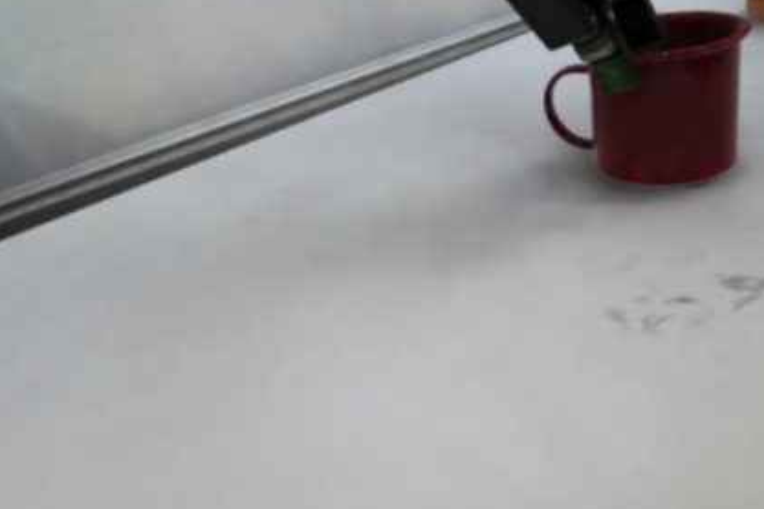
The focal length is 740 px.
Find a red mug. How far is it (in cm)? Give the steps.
Position in the image: (675, 145)
Endpoints: (544, 97), (739, 97)
Size in the image = 739 - 544 = 195 px
Physical size ≈ 12.3 cm
Distance from the camera = focal length · physical size / size in the image = 740 · 12.3 / 195 = 46.7 cm
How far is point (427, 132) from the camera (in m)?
0.649
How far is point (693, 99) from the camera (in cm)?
43.7
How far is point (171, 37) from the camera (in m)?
0.878
